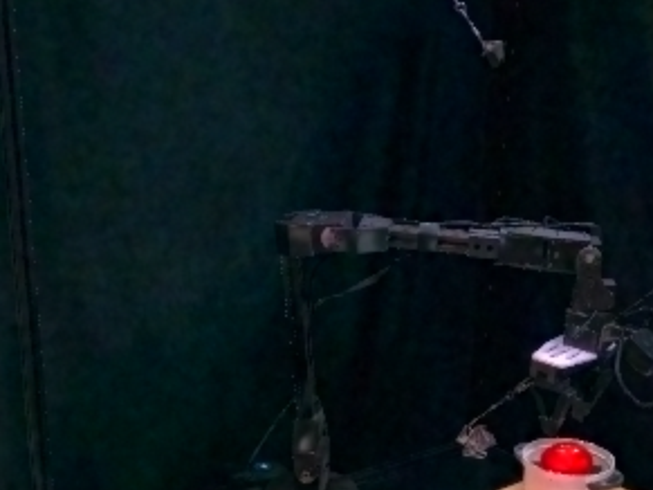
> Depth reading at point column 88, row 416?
1.21 meters.
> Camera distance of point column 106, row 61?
1.15 meters.
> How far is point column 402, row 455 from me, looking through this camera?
1.56 meters.
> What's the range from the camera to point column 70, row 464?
1.21 meters.
